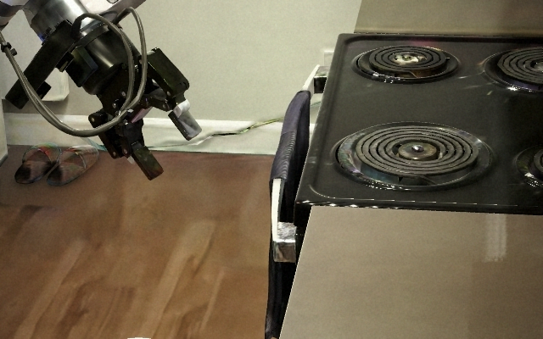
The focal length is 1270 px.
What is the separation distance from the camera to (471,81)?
2249 millimetres

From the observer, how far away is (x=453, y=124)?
6.810ft

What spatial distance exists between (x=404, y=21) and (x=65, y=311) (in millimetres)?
1299

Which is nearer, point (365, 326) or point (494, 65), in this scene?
point (365, 326)

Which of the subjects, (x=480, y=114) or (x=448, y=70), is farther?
(x=448, y=70)

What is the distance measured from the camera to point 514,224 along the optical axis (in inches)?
68.70

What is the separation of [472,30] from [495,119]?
1.480 feet

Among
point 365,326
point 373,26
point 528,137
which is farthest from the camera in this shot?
point 373,26

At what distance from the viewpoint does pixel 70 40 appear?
131.9 cm

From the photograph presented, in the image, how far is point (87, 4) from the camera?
1.388m

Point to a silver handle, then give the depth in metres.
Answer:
(279,243), 1.856 metres

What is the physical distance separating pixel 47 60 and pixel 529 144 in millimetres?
926

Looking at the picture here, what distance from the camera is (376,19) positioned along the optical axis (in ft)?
8.414

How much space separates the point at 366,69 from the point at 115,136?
922mm

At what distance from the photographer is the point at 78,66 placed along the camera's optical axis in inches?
54.77

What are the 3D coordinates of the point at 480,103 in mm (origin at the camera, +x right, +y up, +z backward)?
(355, 112, -2153)

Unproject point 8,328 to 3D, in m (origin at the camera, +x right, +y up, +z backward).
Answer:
(-0.672, -0.407, -3.250)

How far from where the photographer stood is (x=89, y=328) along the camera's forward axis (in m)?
3.242
